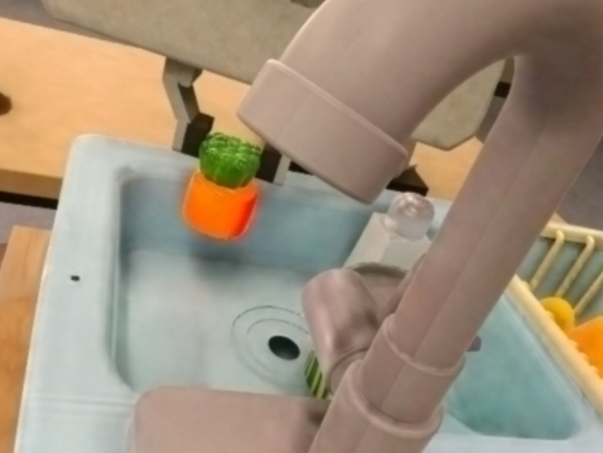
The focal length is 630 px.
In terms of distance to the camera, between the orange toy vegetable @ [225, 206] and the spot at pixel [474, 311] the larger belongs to the orange toy vegetable @ [225, 206].
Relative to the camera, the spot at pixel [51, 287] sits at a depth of 23.4 centimeters.
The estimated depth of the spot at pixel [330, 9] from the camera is 7.5 centimeters.
